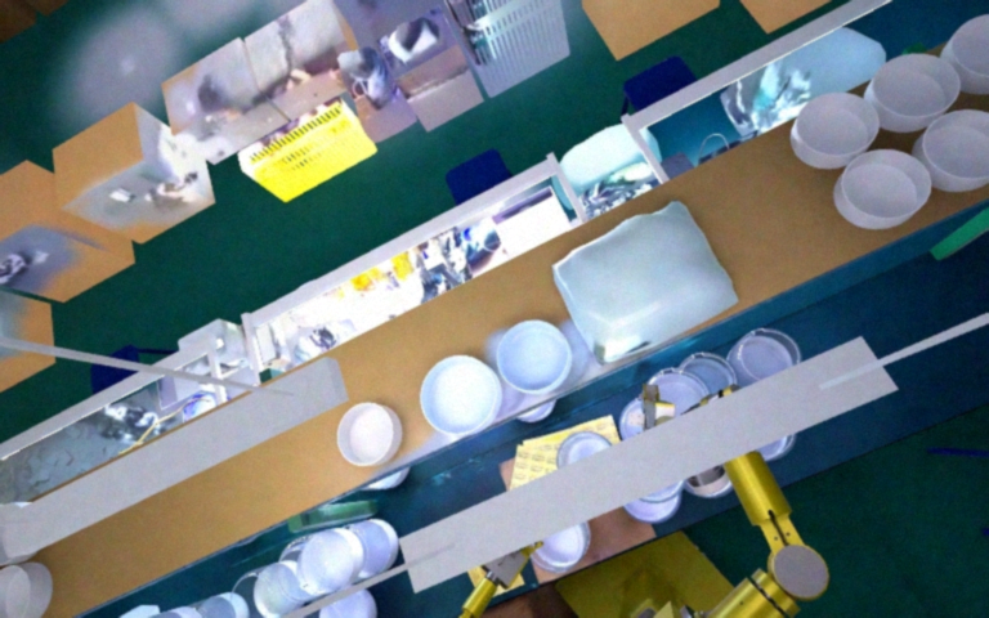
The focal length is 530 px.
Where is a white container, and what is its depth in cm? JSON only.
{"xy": [371, 429], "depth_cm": 144.1}
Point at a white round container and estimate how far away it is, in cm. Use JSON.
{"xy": [471, 399], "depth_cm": 139.1}
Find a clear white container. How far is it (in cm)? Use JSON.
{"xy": [321, 567], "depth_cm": 163.1}
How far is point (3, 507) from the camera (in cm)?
163.2
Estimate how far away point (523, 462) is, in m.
1.741
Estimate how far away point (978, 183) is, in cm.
117.4
